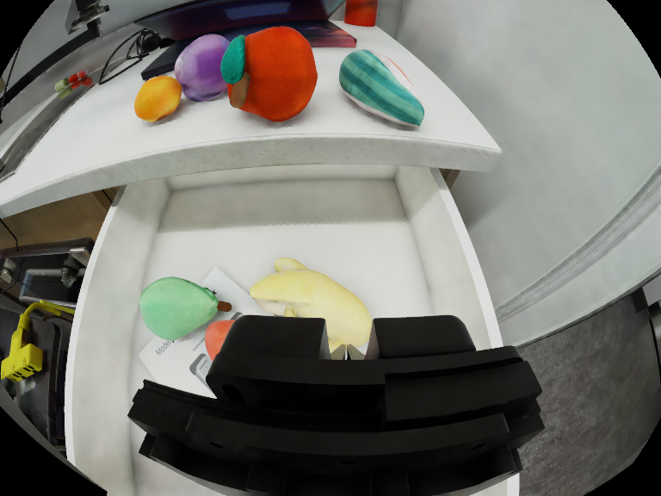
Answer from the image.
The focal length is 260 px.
(1) From the camera, how far is the small orange toy fruit located at x=166, y=92? Round it.
Solution: 0.17 m.
(2) From the camera, how far is the red toy located at x=275, y=73? Round it.
Solution: 0.14 m.
(3) From the camera, how far is the surface at x=457, y=144? Round it.
Solution: 0.19 m.
(4) From the camera, how far is the green striped toy located at x=363, y=86? Round it.
Solution: 0.18 m.
(5) From the camera, how far is the surface at x=182, y=65? Round it.
Solution: 0.17 m.
(6) From the camera, how far is the surface at x=73, y=168? Round it.
Solution: 0.16 m.
(7) Estimate how far from the lens the surface at x=210, y=9 is. Round it.
Solution: 0.25 m, roughly.
